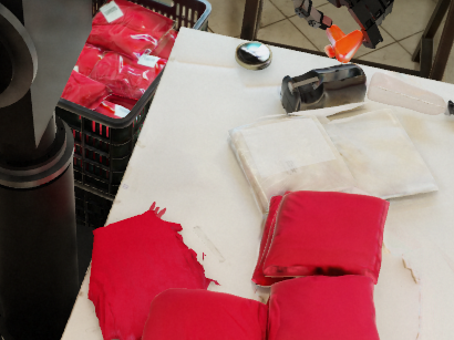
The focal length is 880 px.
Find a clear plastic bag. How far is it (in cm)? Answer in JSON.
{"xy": [309, 144], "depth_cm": 184.4}
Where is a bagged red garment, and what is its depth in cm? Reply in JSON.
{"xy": [130, 23], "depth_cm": 257.0}
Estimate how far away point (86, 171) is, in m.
2.39
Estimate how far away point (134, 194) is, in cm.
178.0
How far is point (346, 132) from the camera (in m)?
1.91
